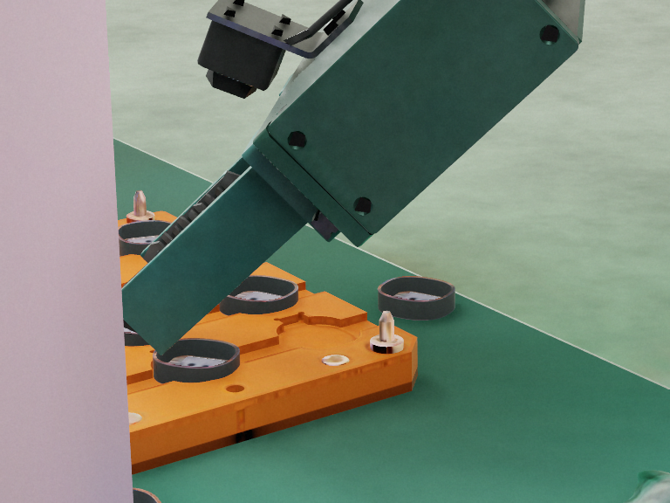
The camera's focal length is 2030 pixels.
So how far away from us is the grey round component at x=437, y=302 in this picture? 0.757 meters.
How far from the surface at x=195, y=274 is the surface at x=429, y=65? 0.123 meters.
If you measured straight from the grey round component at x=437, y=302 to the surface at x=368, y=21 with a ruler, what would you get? 0.195 meters.
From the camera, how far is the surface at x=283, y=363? 0.683 meters.
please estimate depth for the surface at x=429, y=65 0.563 meters.
